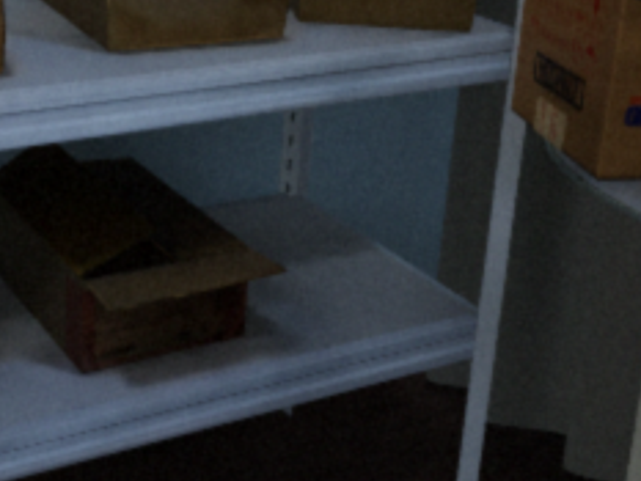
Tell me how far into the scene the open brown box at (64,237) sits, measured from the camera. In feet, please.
4.9 feet
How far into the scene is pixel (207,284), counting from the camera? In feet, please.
4.7 feet
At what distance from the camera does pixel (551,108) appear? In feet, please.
4.5 feet
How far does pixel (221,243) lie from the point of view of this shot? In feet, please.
5.1 feet
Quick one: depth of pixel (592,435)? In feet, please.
6.6 feet
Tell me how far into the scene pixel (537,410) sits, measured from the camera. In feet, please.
7.1 feet
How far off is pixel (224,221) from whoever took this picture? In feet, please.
6.3 feet
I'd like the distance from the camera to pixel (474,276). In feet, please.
7.2 feet
